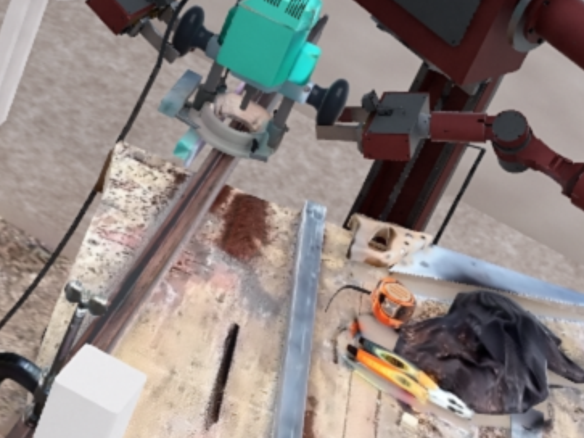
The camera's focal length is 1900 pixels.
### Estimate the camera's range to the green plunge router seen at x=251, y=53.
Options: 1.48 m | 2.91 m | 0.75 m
2.91 m

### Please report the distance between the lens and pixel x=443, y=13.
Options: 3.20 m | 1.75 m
3.20 m

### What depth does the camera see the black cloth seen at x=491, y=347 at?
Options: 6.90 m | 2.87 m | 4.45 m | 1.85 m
2.87 m

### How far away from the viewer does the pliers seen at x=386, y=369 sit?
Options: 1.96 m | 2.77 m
2.77 m

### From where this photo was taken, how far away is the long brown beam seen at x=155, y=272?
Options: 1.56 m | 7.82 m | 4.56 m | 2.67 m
2.67 m

